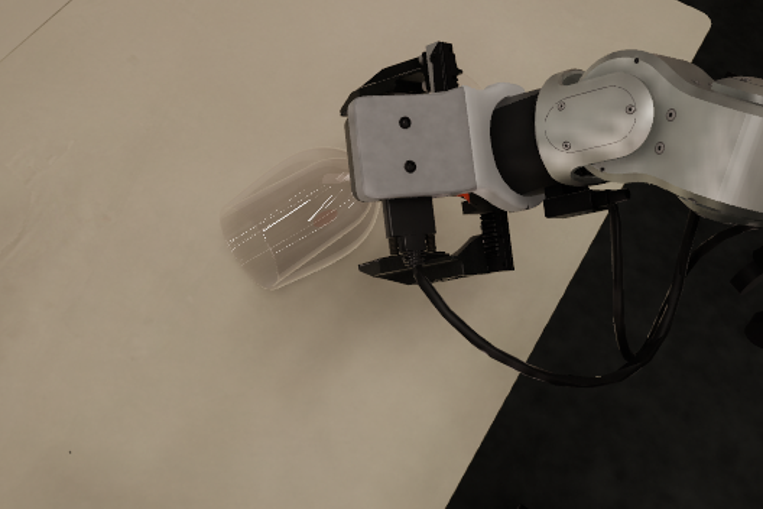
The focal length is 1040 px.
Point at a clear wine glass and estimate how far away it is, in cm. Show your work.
Position in the image: (312, 217)
Endpoints: (267, 169), (329, 264)
Size in pixels = sqrt((329 - 267)**2 + (264 - 169)**2) = 113 px
Real size ~ 6.6 cm
Depth = focal length * real size / size in pixels = 1040 * 6.6 / 113 = 60.7 cm
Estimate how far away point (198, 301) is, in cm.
61.9
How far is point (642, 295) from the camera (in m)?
1.594
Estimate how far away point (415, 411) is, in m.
0.600
